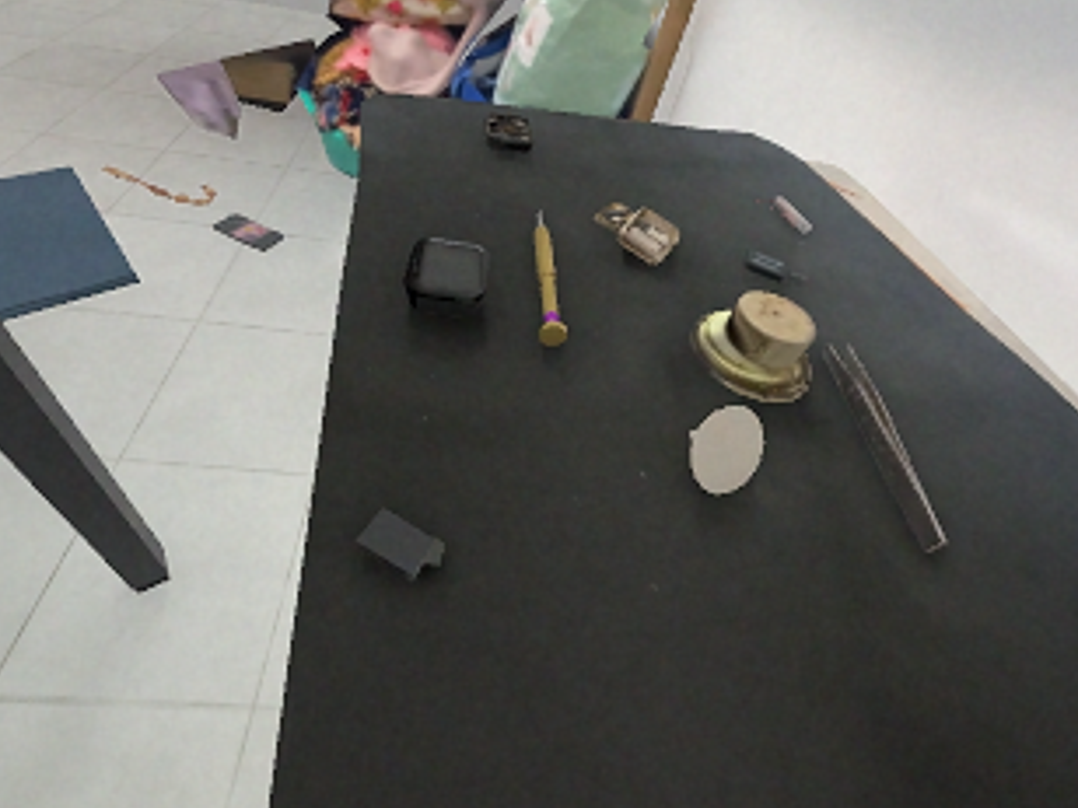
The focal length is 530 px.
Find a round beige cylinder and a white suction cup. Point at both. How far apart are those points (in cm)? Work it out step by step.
Round beige cylinder: at (771, 348), depth ≈ 25.9 cm
White suction cup: at (729, 449), depth ≈ 22.3 cm
Difference across the image ≈ 5.7 cm
Depth difference = 25.9 − 22.3 = 3.6 cm
Straight-line distance = √(difference across the image² + depth difference²) = √(5.7² + 3.6²) = 6.7 cm
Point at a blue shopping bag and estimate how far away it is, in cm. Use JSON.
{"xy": [470, 82], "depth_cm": 119.9}
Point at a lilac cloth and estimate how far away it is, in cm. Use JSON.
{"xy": [201, 106], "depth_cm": 158.2}
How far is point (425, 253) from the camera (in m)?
0.276
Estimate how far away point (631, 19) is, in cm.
102.5
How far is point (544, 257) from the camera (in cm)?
30.9
